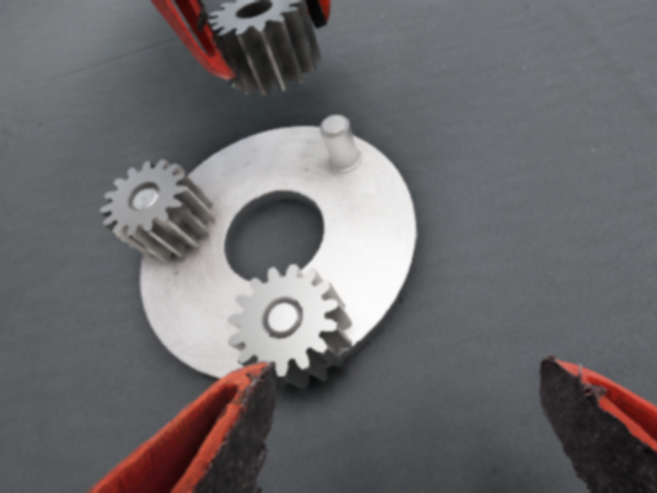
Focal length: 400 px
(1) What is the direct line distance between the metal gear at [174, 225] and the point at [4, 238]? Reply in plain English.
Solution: A string stretched from the metal gear at [174, 225] to the point at [4, 238] would measure 5.4 inches.
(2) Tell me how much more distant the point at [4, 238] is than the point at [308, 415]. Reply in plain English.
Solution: The depth offset of the point at [4, 238] relative to the point at [308, 415] is 3.6 inches.
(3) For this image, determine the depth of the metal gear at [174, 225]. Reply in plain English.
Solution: The metal gear at [174, 225] has a depth from the camera of 7.4 inches.
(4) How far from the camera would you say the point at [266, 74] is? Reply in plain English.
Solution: From the look of it, the point at [266, 74] is 6.7 inches from the camera.
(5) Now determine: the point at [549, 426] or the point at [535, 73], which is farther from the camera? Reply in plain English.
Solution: Comparing the point at [535, 73] and the point at [549, 426], the more distant object is the point at [535, 73].
